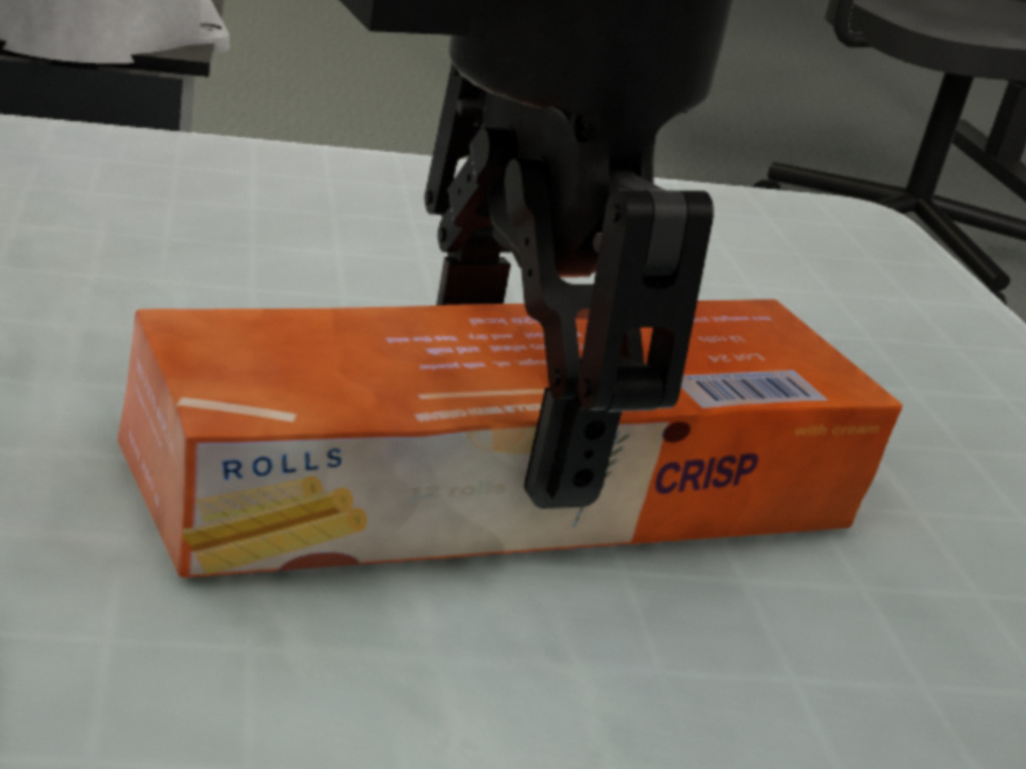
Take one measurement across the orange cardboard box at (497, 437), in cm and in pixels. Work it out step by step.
True size ≈ 24.5 cm
Edges: (117, 444), (891, 431)
Size in the image = sqrt((891 - 117)^2 + (444 - 431)^2) = 774 px
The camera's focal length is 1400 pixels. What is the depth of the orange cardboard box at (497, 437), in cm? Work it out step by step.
Depth = focal length * true size / size in the image = 1400 * 24.5 / 774 = 44.3 cm
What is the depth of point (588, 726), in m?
0.370
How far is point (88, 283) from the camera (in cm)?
57.4
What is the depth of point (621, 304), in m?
0.358
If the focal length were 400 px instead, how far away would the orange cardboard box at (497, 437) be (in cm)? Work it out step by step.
Depth = focal length * true size / size in the image = 400 * 24.5 / 774 = 12.7 cm
